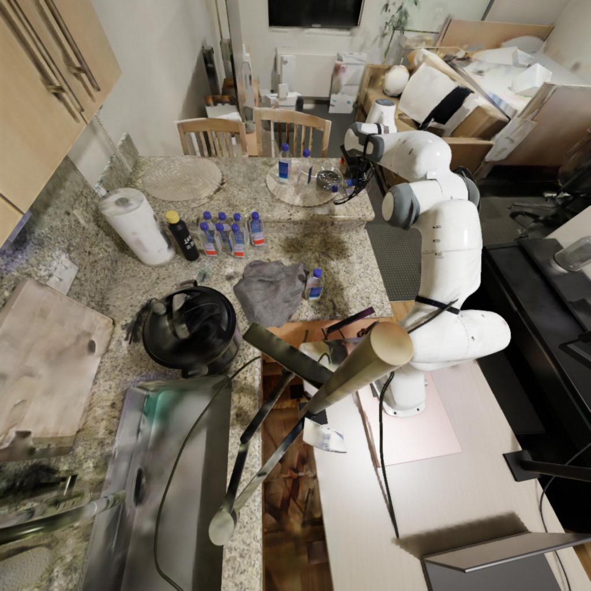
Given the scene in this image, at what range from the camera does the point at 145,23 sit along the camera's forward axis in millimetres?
1390

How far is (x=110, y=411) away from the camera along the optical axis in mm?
737

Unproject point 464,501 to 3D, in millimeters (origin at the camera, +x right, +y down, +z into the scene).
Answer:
(490, 596, 669)

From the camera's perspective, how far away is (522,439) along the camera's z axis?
145.9 centimetres

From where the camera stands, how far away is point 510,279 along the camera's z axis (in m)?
1.232

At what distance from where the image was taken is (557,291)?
1167mm

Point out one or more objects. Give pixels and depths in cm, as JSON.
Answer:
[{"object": "paper towel roll", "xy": [143, 228], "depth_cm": 85.2}, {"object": "pressure cooker", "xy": [183, 335], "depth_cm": 60.0}, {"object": "round woven placemat", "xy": [167, 179], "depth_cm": 113.5}, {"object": "gray towel", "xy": [267, 283], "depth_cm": 99.1}, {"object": "wooden seat", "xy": [210, 123], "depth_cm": 122.2}]

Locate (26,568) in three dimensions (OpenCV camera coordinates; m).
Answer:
(-0.658, 0.666, 0.564)

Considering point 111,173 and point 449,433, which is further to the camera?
point 111,173

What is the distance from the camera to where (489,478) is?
0.699 meters

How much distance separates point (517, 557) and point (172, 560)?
0.931 metres

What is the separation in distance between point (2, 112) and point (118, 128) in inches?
40.21

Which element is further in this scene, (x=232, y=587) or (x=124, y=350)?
(x=124, y=350)

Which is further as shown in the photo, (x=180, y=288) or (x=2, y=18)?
(x=180, y=288)

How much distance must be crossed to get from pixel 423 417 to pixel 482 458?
0.203m

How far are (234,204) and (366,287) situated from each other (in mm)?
721

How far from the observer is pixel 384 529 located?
62.9cm

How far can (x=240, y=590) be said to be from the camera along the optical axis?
56.6 centimetres
